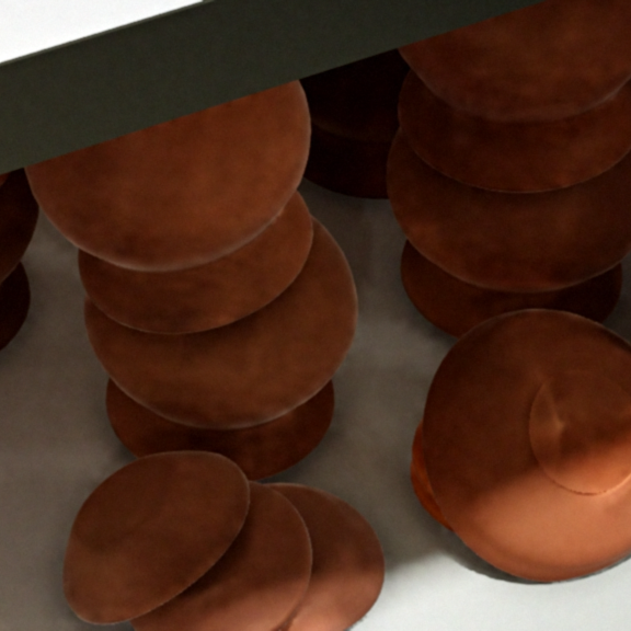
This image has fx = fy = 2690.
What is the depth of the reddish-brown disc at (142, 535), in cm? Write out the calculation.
Real size ≈ 6.6 cm
Endpoints: (65, 597), (234, 462)
Apparent size = √((234 - 65)² + (597 - 462)²) = 216 px
Depth = focal length · real size / apparent size = 2690 · 6.6 / 216 = 82.2 cm
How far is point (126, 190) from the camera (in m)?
0.769
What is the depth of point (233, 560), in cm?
80.3
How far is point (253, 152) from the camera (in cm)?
77.2
